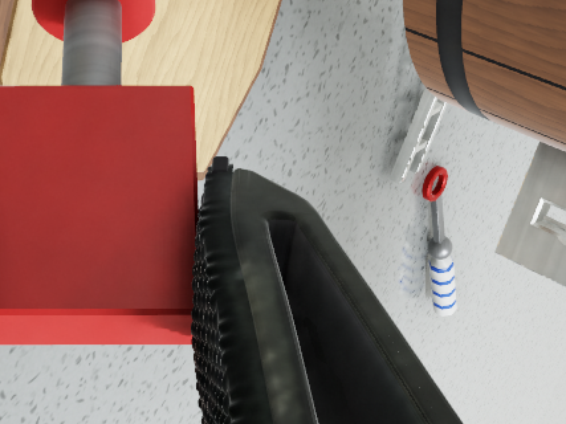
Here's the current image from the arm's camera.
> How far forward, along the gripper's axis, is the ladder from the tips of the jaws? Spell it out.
three hundred thirty-eight millimetres
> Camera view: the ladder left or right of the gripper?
right
